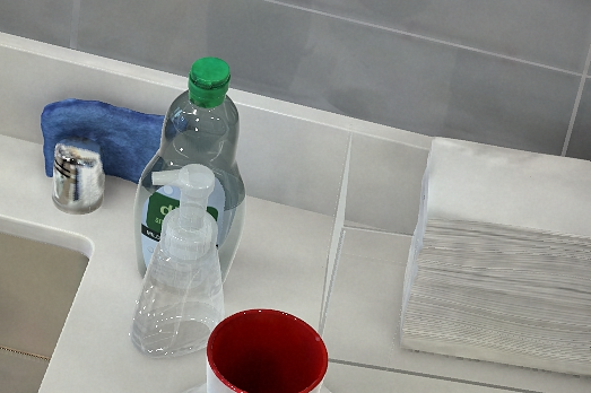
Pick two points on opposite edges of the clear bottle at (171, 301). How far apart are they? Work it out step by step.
Physical span ≈ 6.9 cm
Endpoints: (137, 298), (223, 306)
Apparent span = √((223 - 137)² + (306 - 298)²) = 86 px
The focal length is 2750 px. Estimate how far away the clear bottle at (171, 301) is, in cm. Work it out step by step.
Distance from the camera = focal length · physical span / apparent span = 2750 · 6.9 / 86 = 220.6 cm
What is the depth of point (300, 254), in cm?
223.2
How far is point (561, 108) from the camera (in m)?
2.145
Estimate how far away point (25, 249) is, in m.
2.252
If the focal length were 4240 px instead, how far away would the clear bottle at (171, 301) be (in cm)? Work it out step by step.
Distance from the camera = focal length · physical span / apparent span = 4240 · 6.9 / 86 = 340.2 cm
